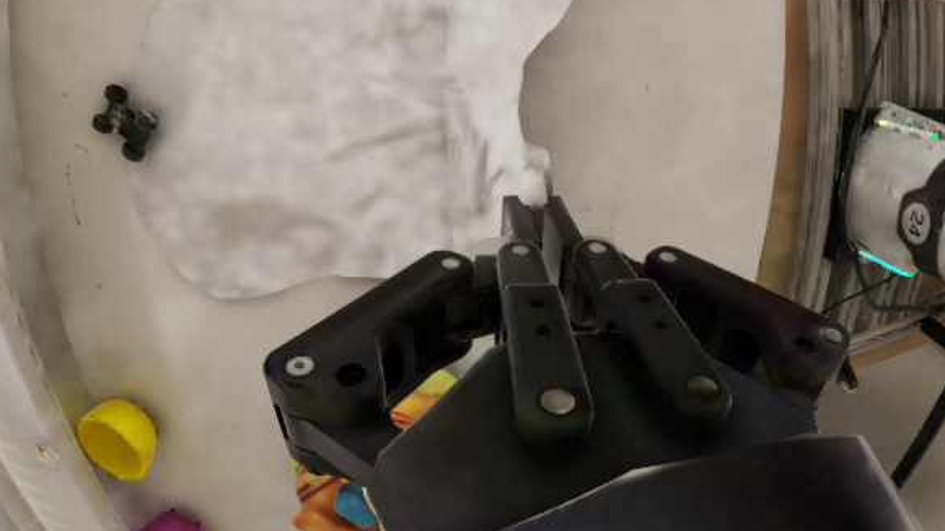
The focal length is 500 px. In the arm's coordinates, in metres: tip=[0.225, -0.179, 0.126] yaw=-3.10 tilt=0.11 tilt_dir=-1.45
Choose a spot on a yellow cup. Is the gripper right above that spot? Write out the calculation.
Yellow cup: pixel (118, 453)
Spot straight below the gripper: (506, 178)
Gap right in the image: about -0.261 m
Gap up in the image: about -0.198 m
Image right, in the arm's axes = (cos(yaw), sin(yaw)) = (cos(-3.10), sin(-3.10)) = (-0.999, -0.042)
Image up, in the arm's axes = (-sin(yaw), cos(yaw)) = (0.042, -0.999)
Move = gap right * image right + gap up * image up = -0.261 * (-0.999, -0.042) + (-0.198) * (0.042, -0.999) = (0.252, 0.209) m
Goal = tip + move = (0.225, -0.179) + (0.252, 0.209) = (0.477, 0.030) m
Distance to move = sqrt(0.252^2 + 0.209^2) = 0.327 m
Lined up (within 0.02 m)? 0.327 >= 0.02, so no
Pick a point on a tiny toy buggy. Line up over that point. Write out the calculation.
Tiny toy buggy: pixel (119, 122)
Spot straight below the gripper: (506, 178)
Gap right in the image: about -0.192 m
Gap up in the image: about 0.032 m
Image right, in the arm's axes = (cos(yaw), sin(yaw)) = (cos(-3.10), sin(-3.10)) = (-0.999, -0.042)
Image up, in the arm's axes = (-sin(yaw), cos(yaw)) = (0.042, -0.999)
Move = gap right * image right + gap up * image up = -0.192 * (-0.999, -0.042) + 0.032 * (0.042, -0.999) = (0.193, -0.024) m
Goal = tip + move = (0.225, -0.179) + (0.193, -0.024) = (0.418, -0.203) m
Distance to move = sqrt(0.193^2 + (-0.024)^2) = 0.194 m
Lined up before the move (within 0.02 m)? 0.194 >= 0.02, so no
